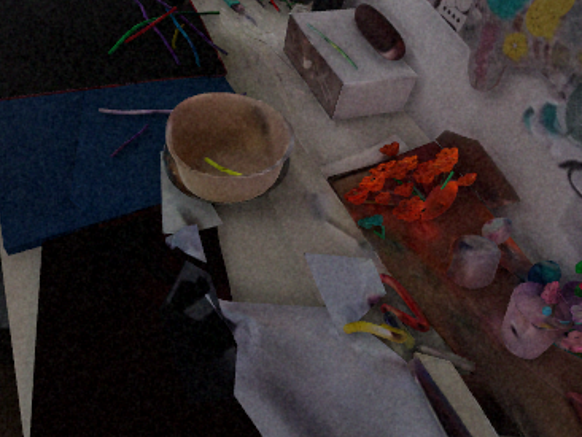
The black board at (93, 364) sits 50.9 cm from the camera.
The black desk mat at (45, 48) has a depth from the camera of 80.2 cm.
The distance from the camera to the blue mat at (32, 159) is 65.5 cm.
